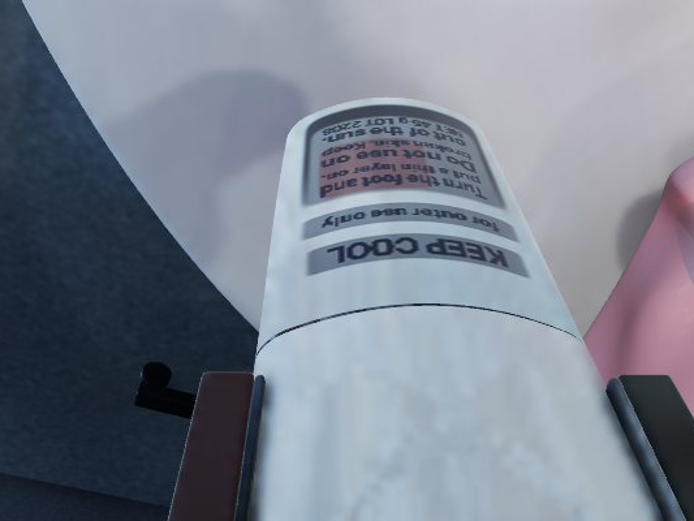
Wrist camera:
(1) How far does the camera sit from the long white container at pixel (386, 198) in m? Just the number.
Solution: 0.112
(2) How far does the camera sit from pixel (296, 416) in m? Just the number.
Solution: 0.076
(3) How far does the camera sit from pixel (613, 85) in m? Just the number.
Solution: 0.244
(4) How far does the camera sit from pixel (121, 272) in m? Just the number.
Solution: 1.544
